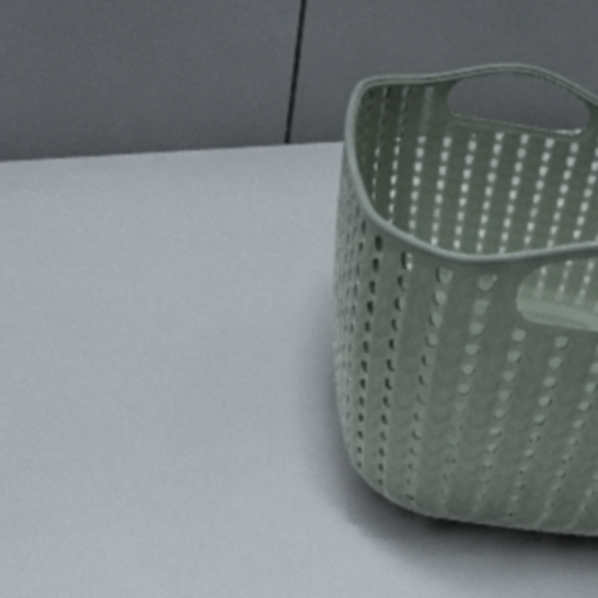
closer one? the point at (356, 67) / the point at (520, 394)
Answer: The point at (520, 394)
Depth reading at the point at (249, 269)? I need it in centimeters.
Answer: Roughly 46.5 centimetres
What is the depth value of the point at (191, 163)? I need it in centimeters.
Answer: Roughly 59.1 centimetres
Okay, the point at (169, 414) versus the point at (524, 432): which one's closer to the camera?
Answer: The point at (524, 432)
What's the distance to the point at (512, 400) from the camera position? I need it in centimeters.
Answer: Roughly 26.5 centimetres
